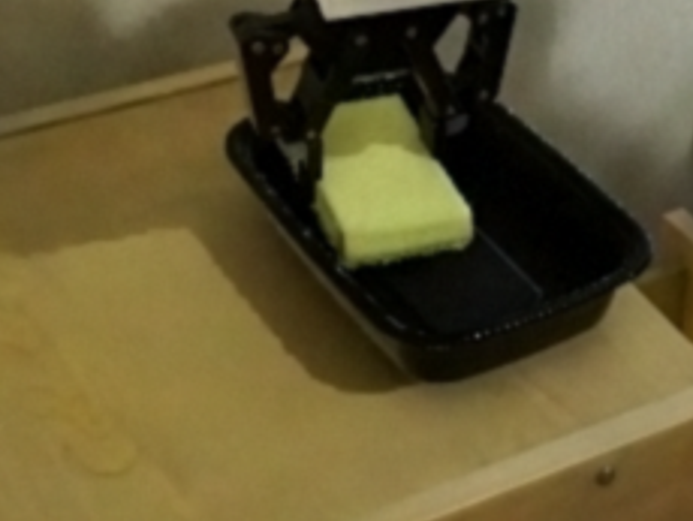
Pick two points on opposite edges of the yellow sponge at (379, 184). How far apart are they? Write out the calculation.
Physical span ~ 6.7 cm
Edges: (317, 216), (431, 159)
Apparent span = sqrt((431 - 317)**2 + (216 - 159)**2) = 127 px
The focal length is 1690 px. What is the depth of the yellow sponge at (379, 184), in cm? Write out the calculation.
Distance = focal length * physical span / apparent span = 1690 * 6.7 / 127 = 89.2 cm
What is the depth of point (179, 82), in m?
1.009
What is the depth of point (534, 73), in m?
1.270
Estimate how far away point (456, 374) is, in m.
0.781
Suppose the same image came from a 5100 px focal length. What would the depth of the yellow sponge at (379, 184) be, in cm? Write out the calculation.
Distance = focal length * physical span / apparent span = 5100 * 6.7 / 127 = 269.1 cm
